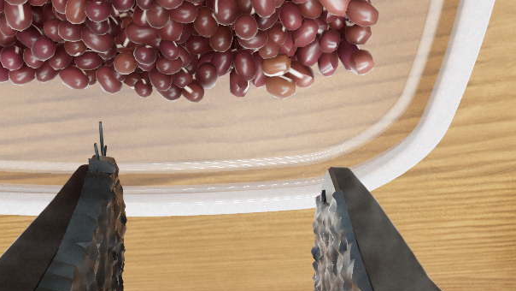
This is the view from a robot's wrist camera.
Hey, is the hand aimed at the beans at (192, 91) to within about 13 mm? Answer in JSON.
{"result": false}
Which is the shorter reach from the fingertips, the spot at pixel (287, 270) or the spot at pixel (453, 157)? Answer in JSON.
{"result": "spot at pixel (453, 157)"}
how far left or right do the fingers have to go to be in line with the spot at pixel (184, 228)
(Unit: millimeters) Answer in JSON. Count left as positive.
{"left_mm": 24}
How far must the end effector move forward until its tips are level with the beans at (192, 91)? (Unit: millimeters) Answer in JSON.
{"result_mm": 62}
